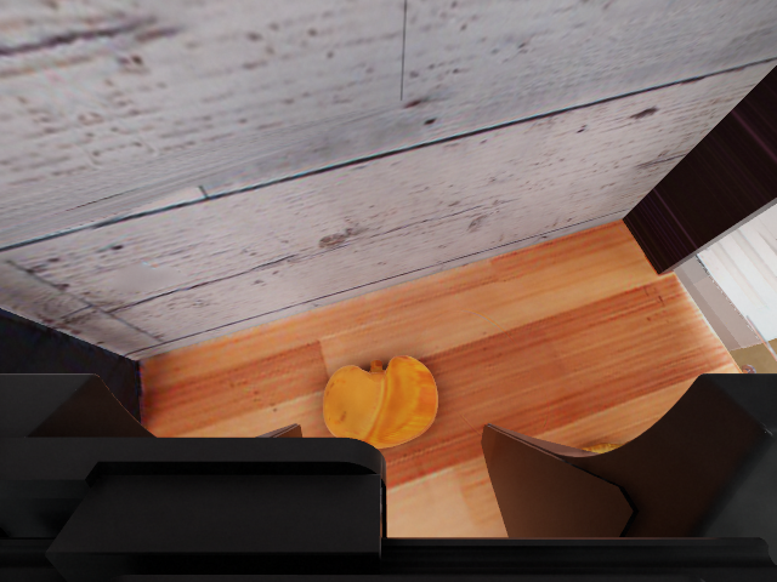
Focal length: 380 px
- How far do the fingertips need to slide left or right to match up with pixel 427,318? In cm, please. Roughly is fine. Number only. Use signs: + is left.
= -2
- In this picture, how far from the camera is the orange toy pumpkin? In cm, please. Roughly is fine. Number only.
= 19
- how far till the fingertips are even with pixel 345,270
In cm, please. Roughly is fine. Number only.
= 8
- Calculate the gripper-frame translation, excluding approach, that aligns the gripper with pixel 345,270. In cm, please. Roughly is fine. Number only. Count left and up as positive.
= 2, 3
- In the wrist camera's image, what's the vertical gap between pixel 738,109 and the gripper's pointing direction? In cm, please. Roughly is fine. Number only. Use signs: + is up.
= 11
- Tell me the along-axis distance from the gripper's tips to pixel 427,318. In cm, please. Roughly is fine. Number only.
= 9
- How far across, left or right, is pixel 738,109 from the jaws? In cm, please. Roughly is fine. Number only. Use signs: + is left.
= -16
- Should the TCP slide left or right to align with the orange toy pumpkin?
= left
